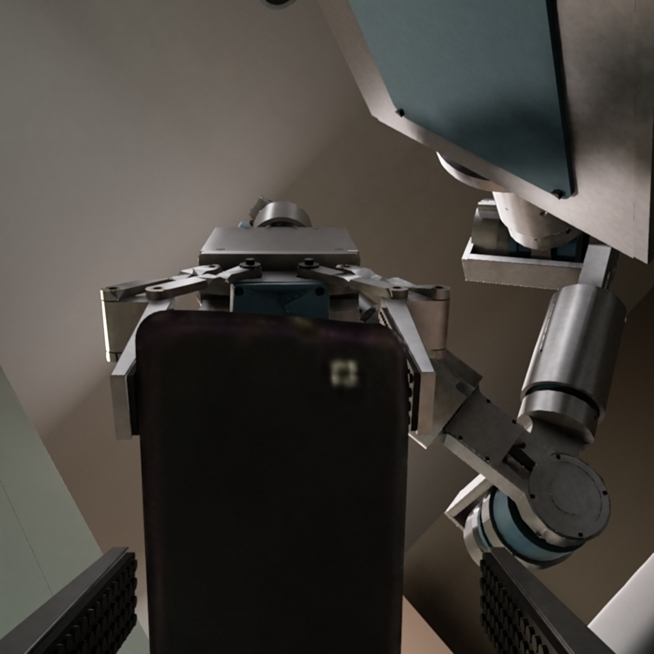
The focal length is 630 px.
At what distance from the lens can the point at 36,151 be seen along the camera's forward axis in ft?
5.445

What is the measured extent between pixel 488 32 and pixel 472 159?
6.05 inches

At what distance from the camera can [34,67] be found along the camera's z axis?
5.071 feet

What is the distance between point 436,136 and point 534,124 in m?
0.137

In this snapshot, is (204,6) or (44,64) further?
(204,6)

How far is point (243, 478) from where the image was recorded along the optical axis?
19.6 cm

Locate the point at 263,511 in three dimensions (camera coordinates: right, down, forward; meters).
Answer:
(-0.020, 0.058, 0.198)

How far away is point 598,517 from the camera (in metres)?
0.454

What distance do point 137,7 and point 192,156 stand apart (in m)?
0.454

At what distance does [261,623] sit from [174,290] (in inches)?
5.30

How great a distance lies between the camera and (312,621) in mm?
204

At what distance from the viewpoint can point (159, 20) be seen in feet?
5.474

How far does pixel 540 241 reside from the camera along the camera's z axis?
25.78 inches

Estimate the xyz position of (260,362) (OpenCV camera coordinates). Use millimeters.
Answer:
(-20, 11, 191)

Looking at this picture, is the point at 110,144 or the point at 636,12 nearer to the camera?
the point at 636,12

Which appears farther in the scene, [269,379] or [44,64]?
[44,64]

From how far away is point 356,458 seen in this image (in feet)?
0.647

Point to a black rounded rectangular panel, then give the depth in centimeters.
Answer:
(290, 437), 19.5 centimeters
